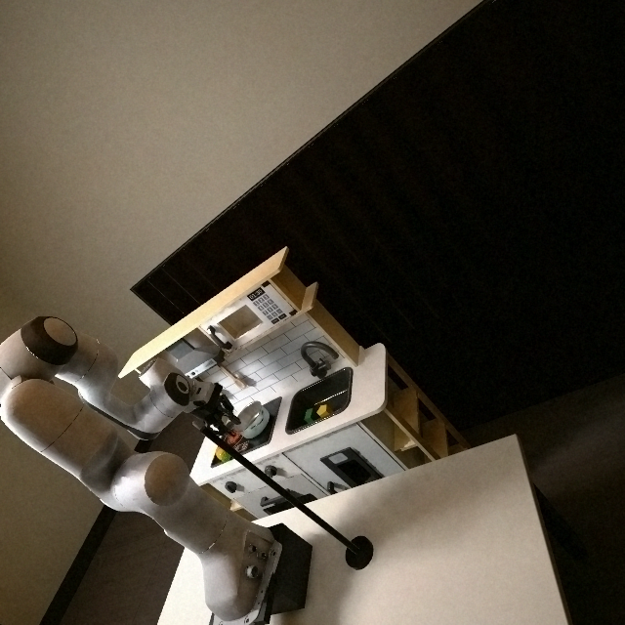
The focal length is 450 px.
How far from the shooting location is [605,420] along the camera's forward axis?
52.12 inches

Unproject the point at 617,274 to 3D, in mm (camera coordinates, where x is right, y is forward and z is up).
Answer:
(1124, 1665, 138)

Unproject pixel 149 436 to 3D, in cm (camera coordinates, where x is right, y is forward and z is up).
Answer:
(-42.5, 118.1, -32.3)

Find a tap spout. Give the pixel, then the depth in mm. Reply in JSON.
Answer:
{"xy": [308, 358], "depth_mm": 1396}

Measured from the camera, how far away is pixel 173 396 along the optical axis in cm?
115.8

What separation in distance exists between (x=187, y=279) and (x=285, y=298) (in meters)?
1.167

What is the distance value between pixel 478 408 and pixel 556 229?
0.789m

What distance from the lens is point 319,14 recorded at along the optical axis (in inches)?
76.78

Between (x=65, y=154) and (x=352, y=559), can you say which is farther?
(x=65, y=154)

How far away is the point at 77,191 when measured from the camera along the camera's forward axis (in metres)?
2.625

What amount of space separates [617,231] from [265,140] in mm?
1624

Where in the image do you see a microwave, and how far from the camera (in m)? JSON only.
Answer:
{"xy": [233, 325], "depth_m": 1.296}

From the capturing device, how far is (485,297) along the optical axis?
6.812 feet

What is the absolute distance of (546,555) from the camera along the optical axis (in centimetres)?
77.2

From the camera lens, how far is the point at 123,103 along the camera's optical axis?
228.8 centimetres

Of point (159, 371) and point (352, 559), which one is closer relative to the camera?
point (352, 559)

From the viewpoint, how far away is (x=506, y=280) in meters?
2.056

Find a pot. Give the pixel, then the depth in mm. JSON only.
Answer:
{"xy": [250, 422], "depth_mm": 1517}

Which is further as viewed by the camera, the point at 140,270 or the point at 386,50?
the point at 140,270

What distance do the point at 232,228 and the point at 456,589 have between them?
65.07 inches
